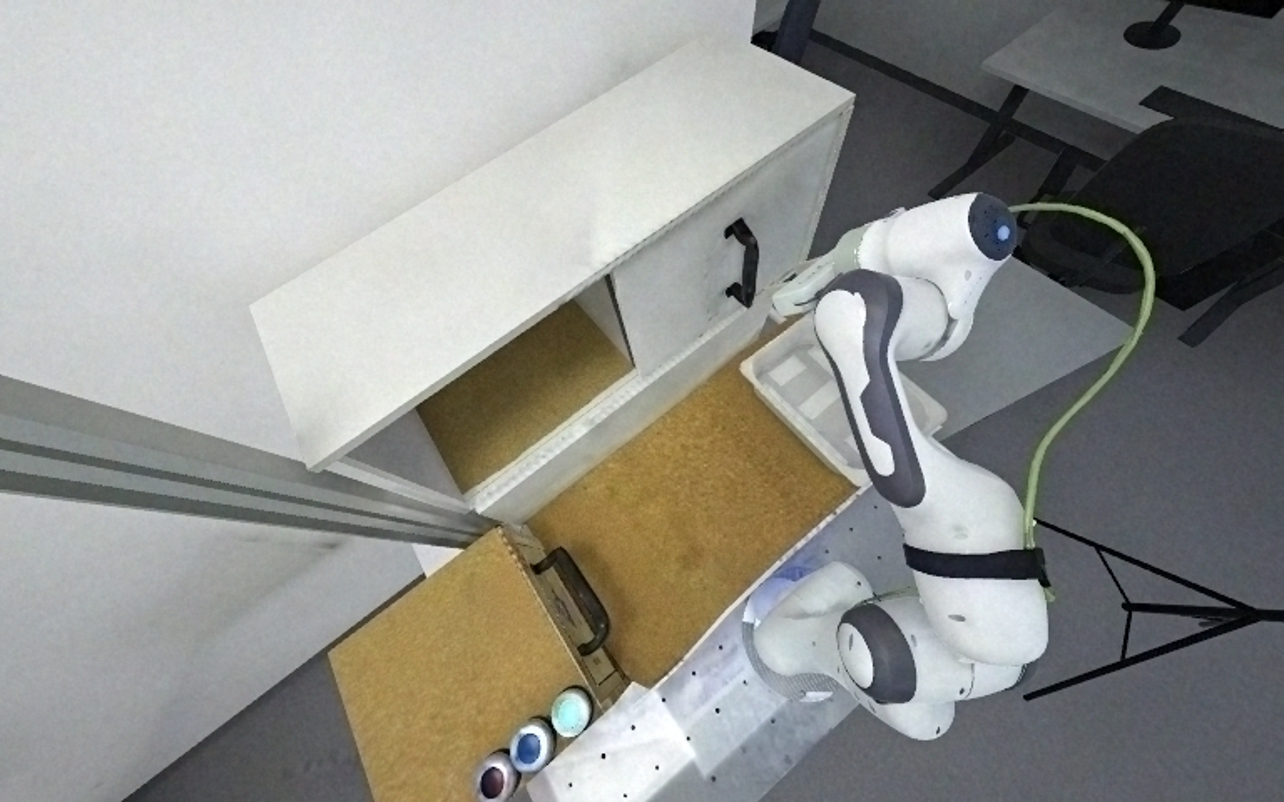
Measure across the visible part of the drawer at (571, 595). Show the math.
Actual size: about 29.7 cm
Edges: (548, 554), (613, 669)
Size in the image = sqrt((613 - 548)^2 + (669 - 554)^2) = 132 px
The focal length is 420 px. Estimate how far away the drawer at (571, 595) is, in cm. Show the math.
Depth = focal length * actual size / size in the image = 420 * 29.7 / 132 = 94.5 cm
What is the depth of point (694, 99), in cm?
74.1
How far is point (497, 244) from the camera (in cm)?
65.6
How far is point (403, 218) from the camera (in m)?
0.715
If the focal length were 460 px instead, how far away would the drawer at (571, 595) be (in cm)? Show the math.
Depth = focal length * actual size / size in the image = 460 * 29.7 / 132 = 103.5 cm
